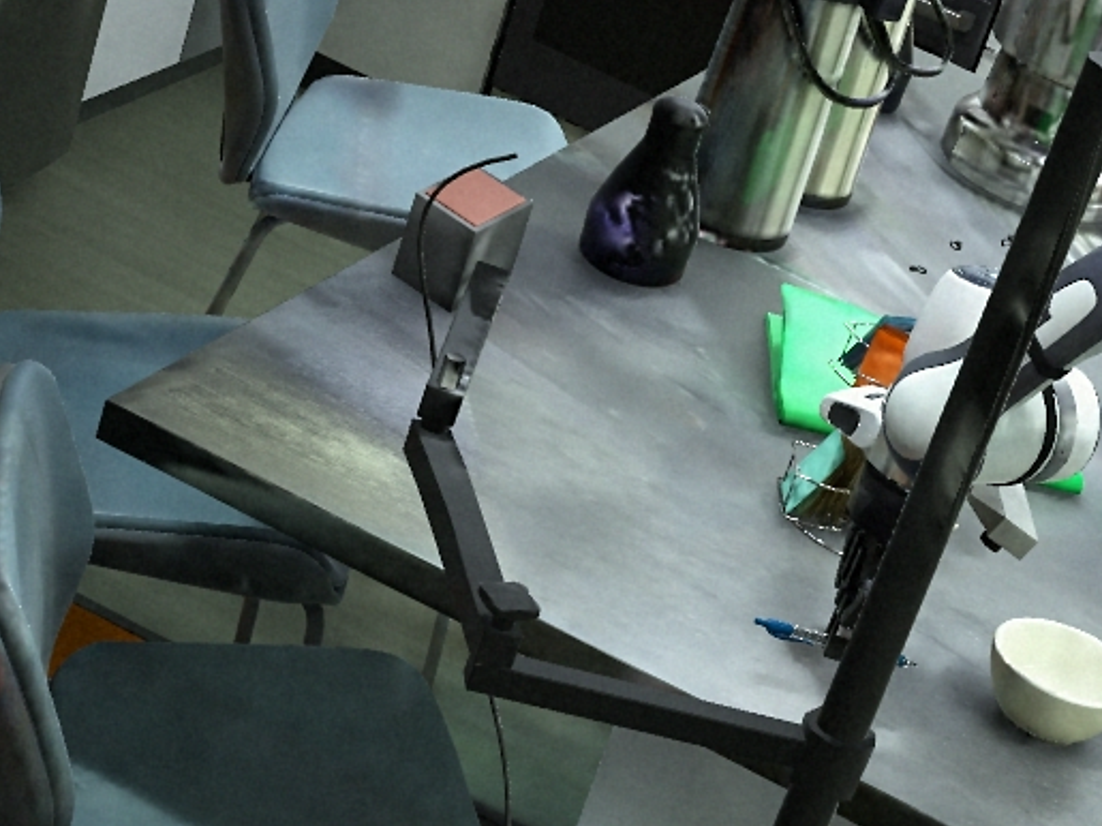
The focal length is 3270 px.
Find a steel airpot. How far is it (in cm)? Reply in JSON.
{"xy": [799, 28], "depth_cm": 335.9}
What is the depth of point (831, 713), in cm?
198.9
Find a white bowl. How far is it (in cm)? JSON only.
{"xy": [1047, 670], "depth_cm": 282.8}
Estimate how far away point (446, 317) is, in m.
3.096
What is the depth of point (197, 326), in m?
3.639
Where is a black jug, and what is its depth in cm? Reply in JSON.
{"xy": [640, 219], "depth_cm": 326.3}
